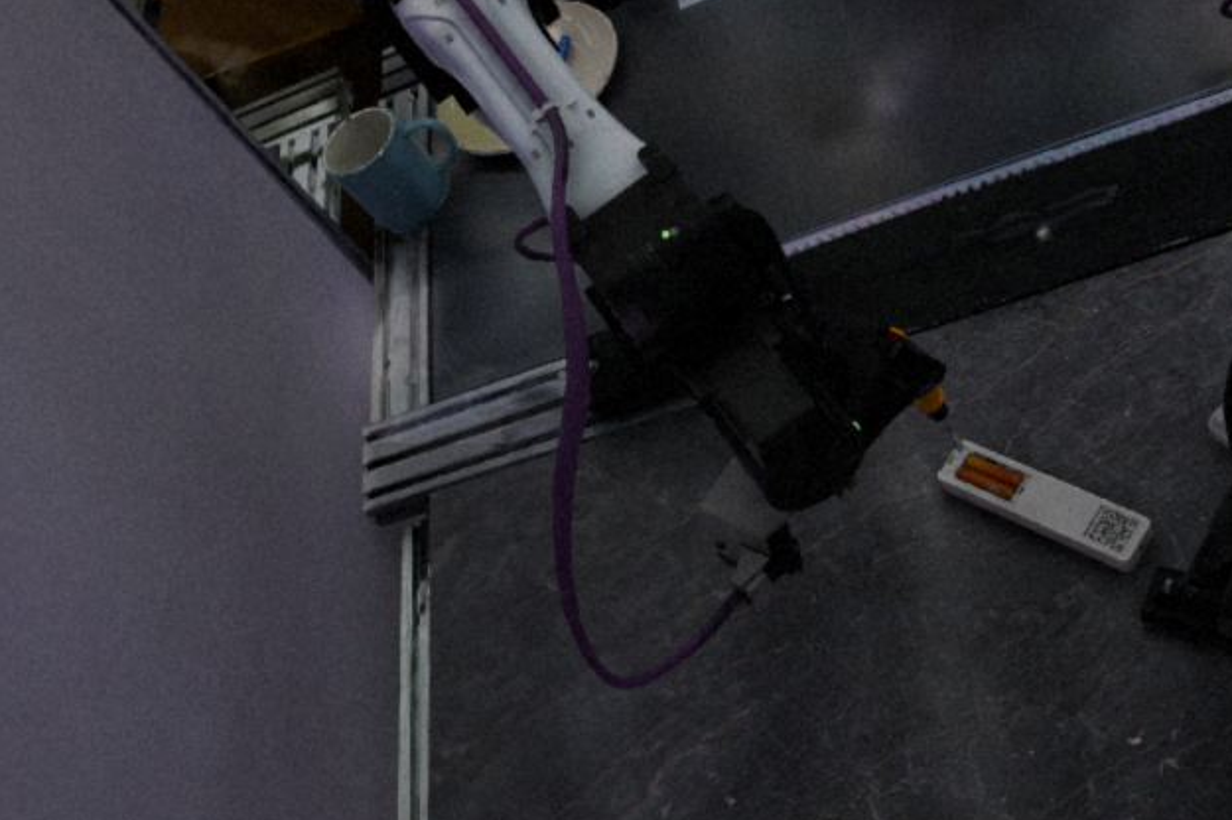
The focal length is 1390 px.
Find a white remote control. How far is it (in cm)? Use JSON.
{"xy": [1083, 525], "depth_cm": 92.5}
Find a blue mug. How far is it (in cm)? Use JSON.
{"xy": [407, 204], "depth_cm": 131.7}
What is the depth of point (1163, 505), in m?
0.934
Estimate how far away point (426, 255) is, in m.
1.324
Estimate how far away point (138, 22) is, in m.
1.126
